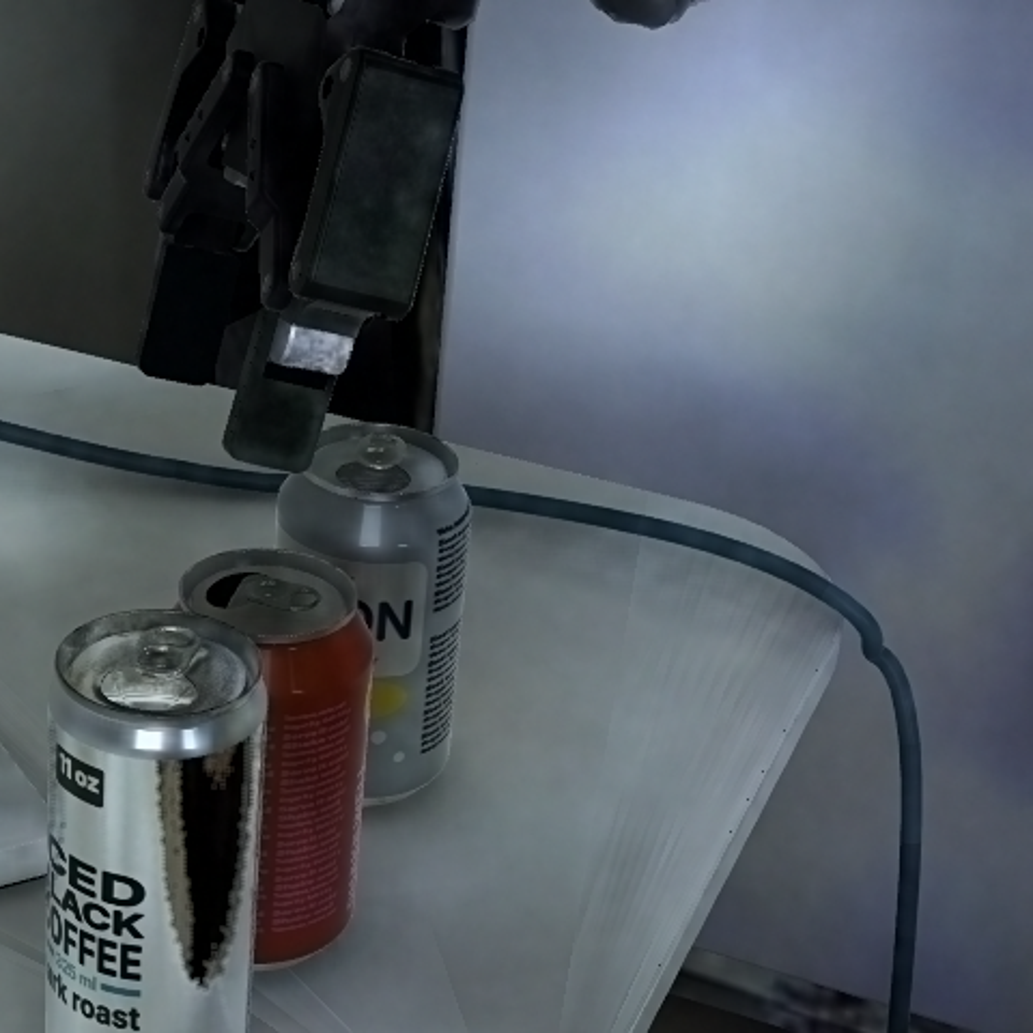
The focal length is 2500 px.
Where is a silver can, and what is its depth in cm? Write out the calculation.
Pixel: (199, 713)
Edges: (47, 820), (260, 822)
Apparent size = sqrt((260 - 47)^2 + (822 - 820)^2) = 213 px
Physical size ≈ 5.6 cm
Depth = focal length * physical size / apparent size = 2500 * 5.6 / 213 = 65.7 cm
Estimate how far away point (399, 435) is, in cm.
85.9
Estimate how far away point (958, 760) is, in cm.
173.8
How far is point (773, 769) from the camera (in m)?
0.92
